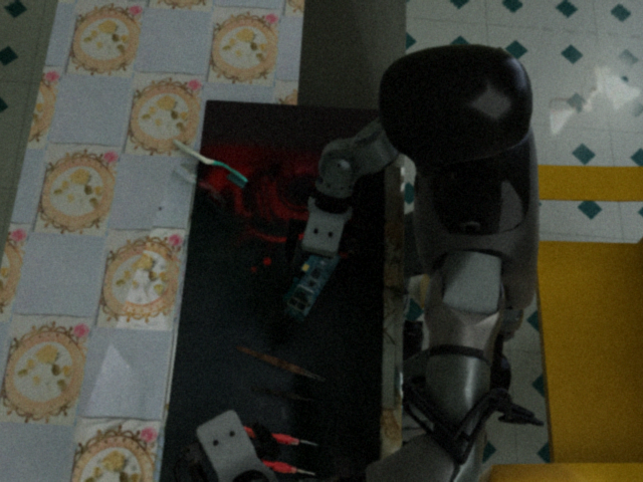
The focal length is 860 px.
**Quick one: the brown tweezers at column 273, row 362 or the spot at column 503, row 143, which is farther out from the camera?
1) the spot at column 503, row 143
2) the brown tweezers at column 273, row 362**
2

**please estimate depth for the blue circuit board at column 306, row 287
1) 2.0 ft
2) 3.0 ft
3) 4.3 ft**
3

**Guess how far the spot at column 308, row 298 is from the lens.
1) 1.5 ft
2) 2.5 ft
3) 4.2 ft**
3

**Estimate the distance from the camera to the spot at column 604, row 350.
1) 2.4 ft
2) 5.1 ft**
2

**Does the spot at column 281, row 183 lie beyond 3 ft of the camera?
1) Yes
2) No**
1

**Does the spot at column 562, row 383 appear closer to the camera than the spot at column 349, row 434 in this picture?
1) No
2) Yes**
1

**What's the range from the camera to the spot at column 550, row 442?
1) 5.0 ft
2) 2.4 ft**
1

